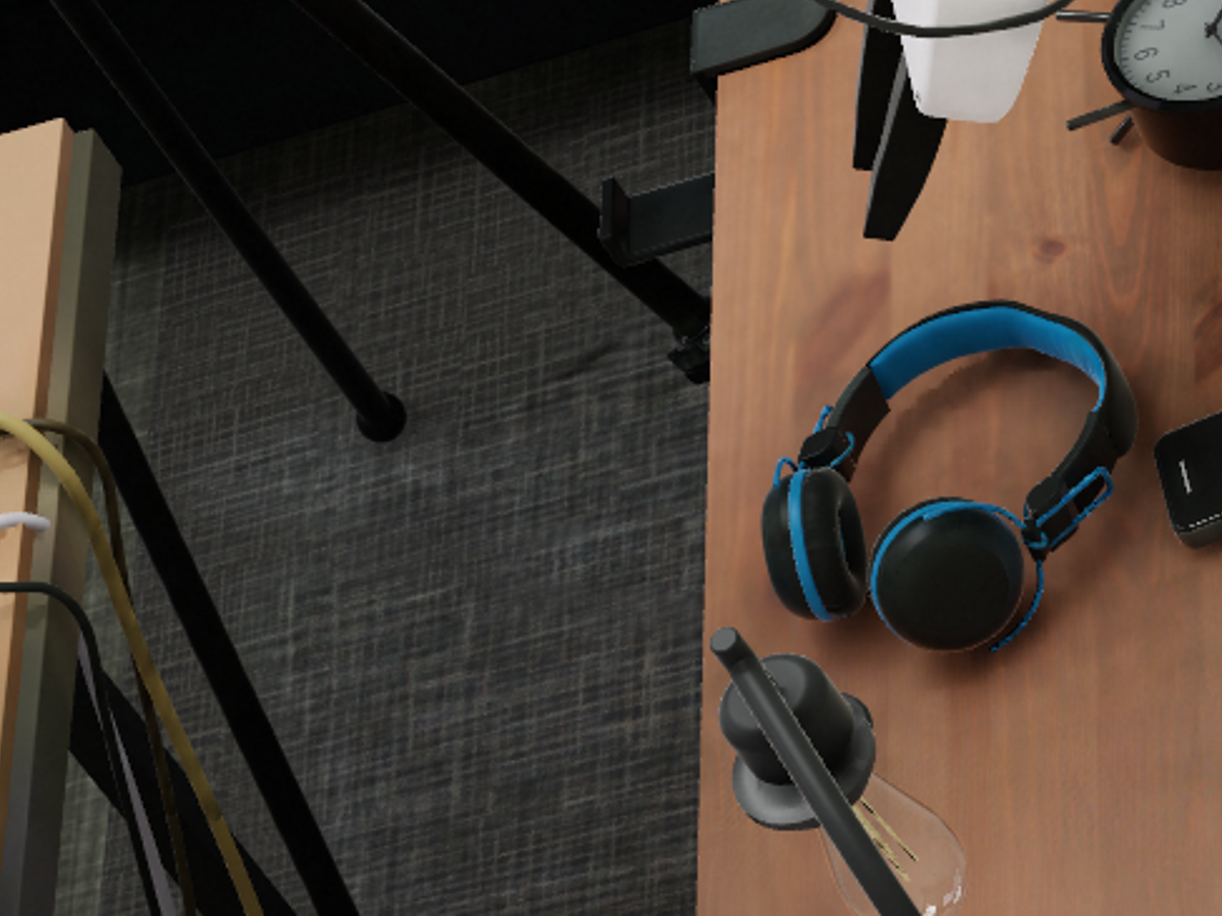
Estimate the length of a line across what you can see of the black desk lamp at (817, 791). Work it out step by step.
Physical size ≈ 4.5 cm
Edge pixels: (782, 830), (873, 732)
Size in the image = sqrt((873 - 782)^2 + (830 - 732)^2) = 134 px
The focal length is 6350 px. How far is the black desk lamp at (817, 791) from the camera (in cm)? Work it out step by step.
Distance from the camera = focal length * physical size / size in the image = 6350 * 4.5 / 134 = 213.2 cm
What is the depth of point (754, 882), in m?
2.57
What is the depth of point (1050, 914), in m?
2.49
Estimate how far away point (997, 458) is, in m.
2.65
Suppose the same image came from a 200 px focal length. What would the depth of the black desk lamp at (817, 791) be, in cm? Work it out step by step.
Distance from the camera = focal length * physical size / size in the image = 200 * 4.5 / 134 = 6.7 cm
